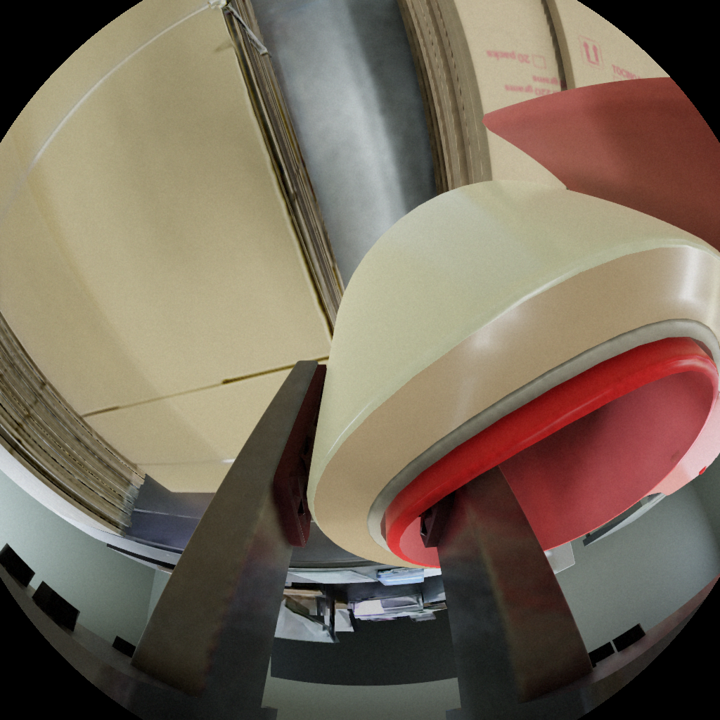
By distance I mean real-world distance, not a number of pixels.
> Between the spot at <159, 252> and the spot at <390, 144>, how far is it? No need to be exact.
26cm
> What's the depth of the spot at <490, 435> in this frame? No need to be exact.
3cm
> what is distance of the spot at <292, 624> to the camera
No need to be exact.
119cm
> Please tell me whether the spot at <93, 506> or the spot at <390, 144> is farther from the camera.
The spot at <93, 506>
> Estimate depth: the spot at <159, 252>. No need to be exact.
19cm
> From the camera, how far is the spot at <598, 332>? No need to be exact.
2cm
